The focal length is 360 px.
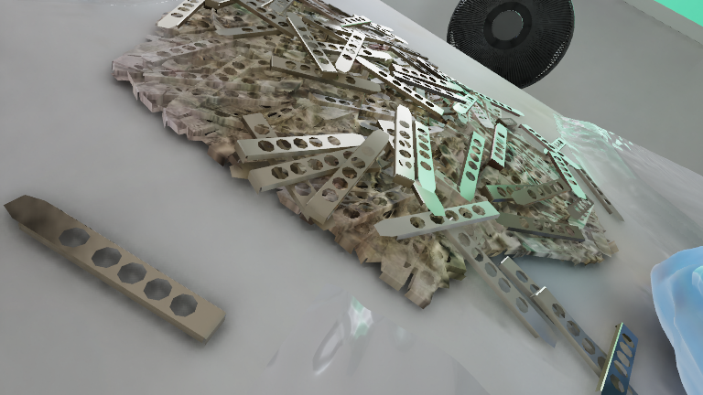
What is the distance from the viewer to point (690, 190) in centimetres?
63.6

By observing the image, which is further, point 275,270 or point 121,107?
point 121,107

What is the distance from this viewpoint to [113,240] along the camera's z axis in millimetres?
194

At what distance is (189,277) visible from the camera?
19.7cm

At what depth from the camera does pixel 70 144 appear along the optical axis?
227 millimetres

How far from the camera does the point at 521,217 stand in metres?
0.35

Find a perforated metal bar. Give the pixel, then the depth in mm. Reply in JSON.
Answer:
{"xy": [300, 200], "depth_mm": 249}

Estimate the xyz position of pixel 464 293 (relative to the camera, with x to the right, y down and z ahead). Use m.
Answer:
(0.085, 0.073, 0.273)

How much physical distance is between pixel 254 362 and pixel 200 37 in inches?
12.94

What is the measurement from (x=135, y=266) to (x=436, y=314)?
0.18 meters

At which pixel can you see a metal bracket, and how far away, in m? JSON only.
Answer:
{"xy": [46, 231], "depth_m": 0.175}

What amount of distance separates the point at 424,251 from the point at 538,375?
111mm

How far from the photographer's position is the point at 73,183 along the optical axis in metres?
0.21

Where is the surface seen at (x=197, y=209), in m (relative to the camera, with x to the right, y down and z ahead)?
(-0.098, 0.008, 0.230)

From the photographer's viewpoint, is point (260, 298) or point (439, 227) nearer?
point (260, 298)

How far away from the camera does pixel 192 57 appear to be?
1.108ft

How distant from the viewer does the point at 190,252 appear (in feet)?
0.68

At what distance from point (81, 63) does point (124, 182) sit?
0.443ft
